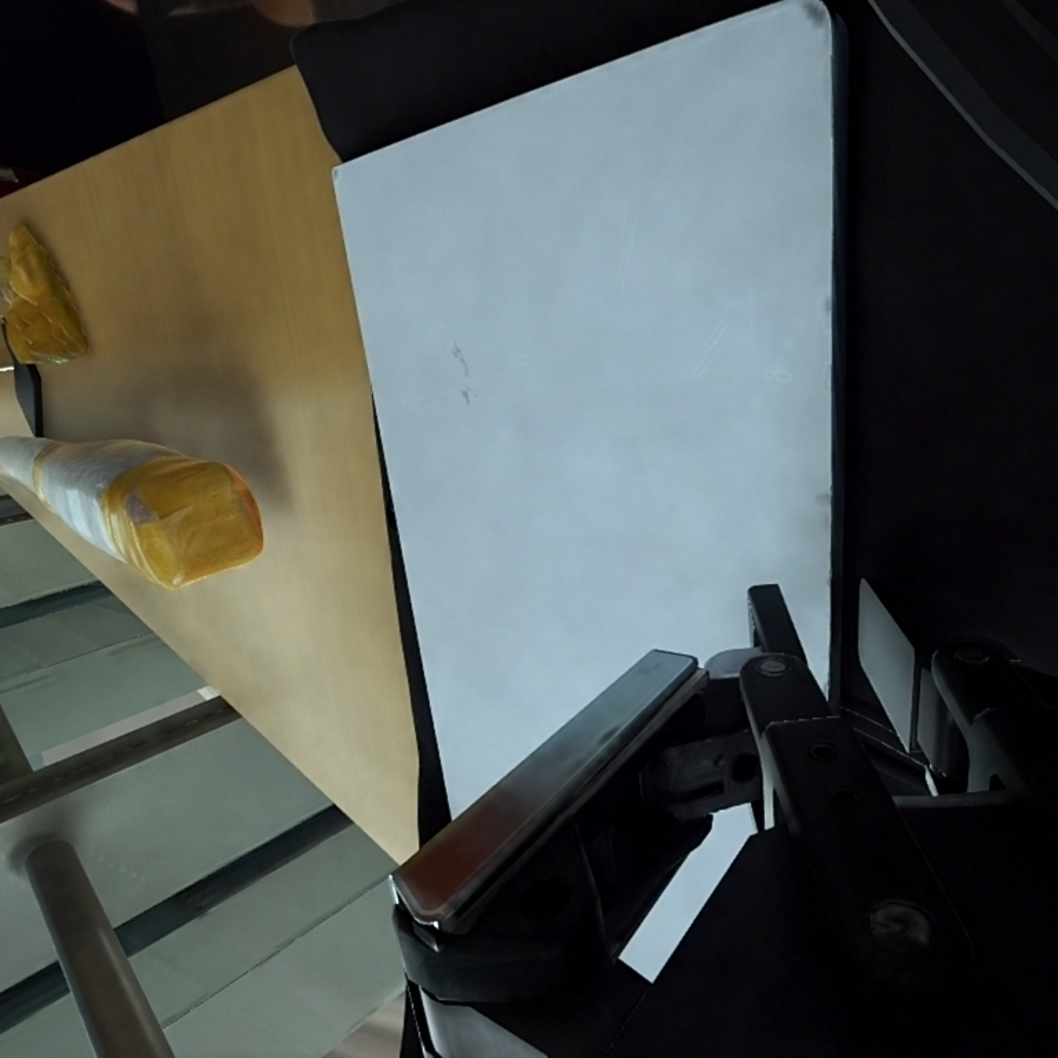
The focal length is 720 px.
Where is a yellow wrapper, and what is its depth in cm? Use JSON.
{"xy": [26, 288], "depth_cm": 65.5}
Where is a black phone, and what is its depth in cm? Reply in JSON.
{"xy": [25, 378], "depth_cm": 87.2}
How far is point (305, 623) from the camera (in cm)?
48.1
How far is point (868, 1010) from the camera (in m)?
0.064
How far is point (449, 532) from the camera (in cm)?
28.0
